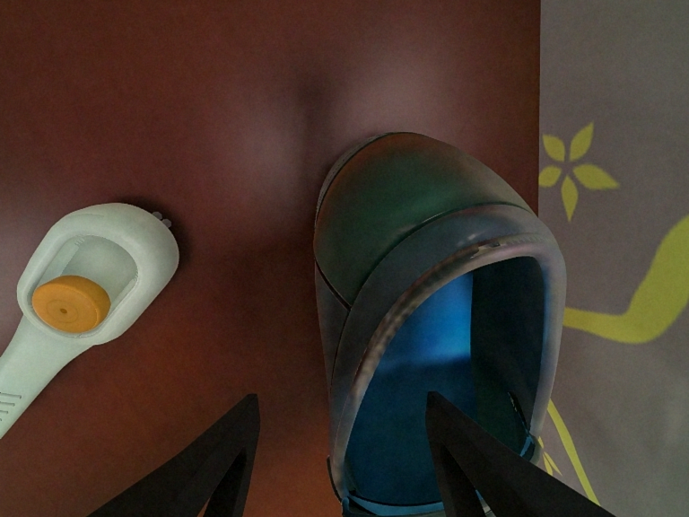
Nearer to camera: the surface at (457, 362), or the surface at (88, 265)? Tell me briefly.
The surface at (88, 265), I think.

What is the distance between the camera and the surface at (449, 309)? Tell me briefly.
The depth is 0.147 metres.

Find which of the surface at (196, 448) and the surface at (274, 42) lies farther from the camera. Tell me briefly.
the surface at (274, 42)

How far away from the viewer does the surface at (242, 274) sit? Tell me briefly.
0.163 metres.

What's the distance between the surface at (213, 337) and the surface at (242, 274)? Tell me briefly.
Best guess: 0.046 metres.

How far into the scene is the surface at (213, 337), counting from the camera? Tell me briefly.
It's about 0.175 metres away.

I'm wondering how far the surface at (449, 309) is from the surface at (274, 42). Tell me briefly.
They're about 0.145 metres apart.

